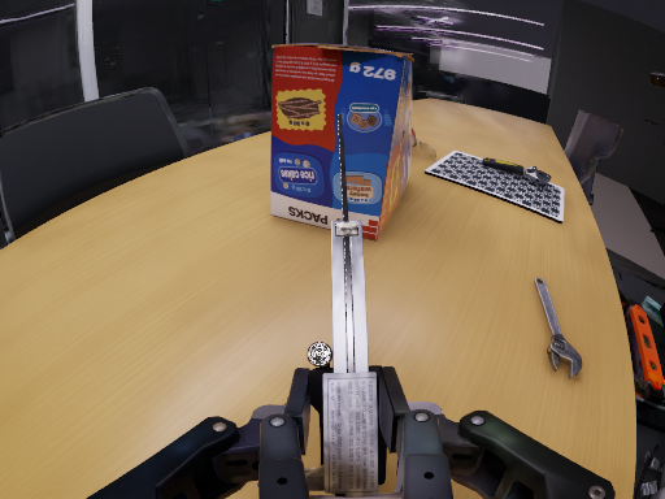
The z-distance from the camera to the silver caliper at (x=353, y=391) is 126 mm.
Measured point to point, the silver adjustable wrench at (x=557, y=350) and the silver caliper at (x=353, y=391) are 230 mm apart.
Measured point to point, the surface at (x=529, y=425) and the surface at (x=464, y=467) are 165 mm apart.
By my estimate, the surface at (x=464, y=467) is 78 mm from the camera.
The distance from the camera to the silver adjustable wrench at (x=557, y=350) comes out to 227 mm.
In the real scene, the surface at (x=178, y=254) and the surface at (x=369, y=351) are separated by 263 mm, point to point.
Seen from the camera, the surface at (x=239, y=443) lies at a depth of 81 mm.
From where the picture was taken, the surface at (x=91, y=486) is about 123 mm away.
